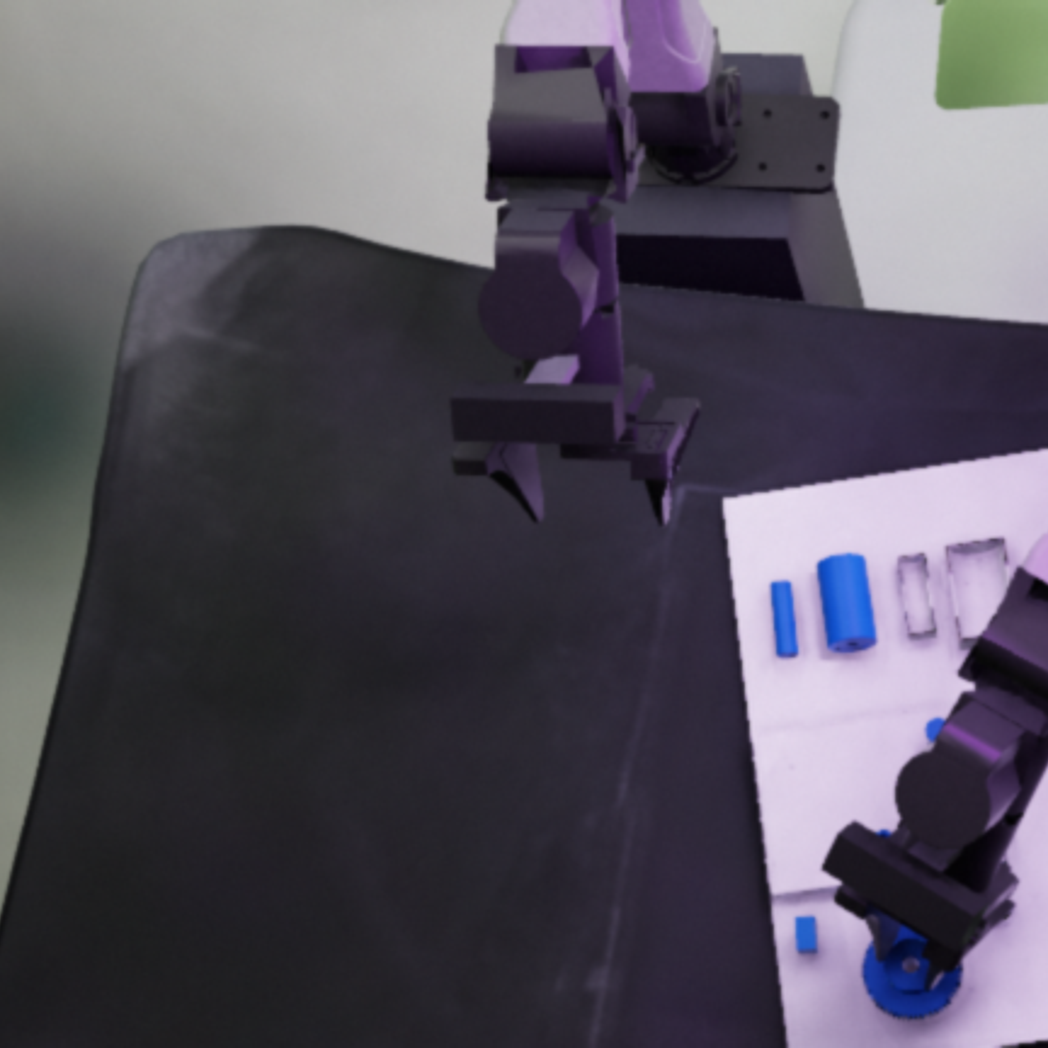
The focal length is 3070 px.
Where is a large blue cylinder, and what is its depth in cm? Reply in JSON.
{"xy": [833, 573], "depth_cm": 197.8}
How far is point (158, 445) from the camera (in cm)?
210.6
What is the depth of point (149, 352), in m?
2.130
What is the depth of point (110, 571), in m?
2.079
